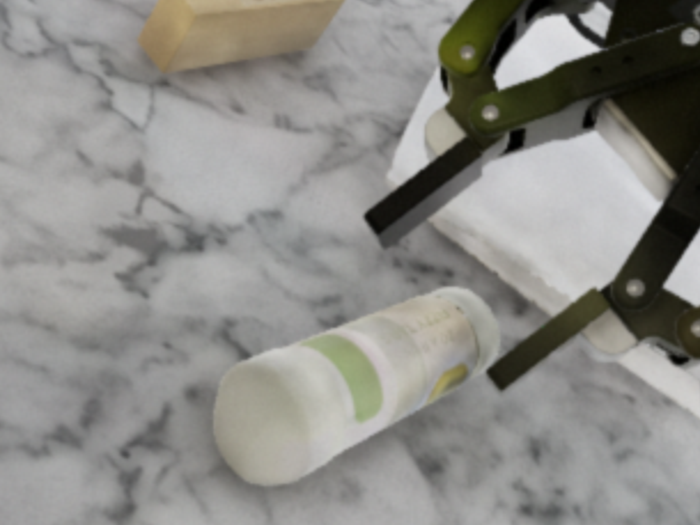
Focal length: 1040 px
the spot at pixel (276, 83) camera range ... 360 millimetres.
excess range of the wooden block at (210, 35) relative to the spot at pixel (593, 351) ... 51 millimetres.
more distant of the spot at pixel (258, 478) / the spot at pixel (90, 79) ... The spot at pixel (90, 79).
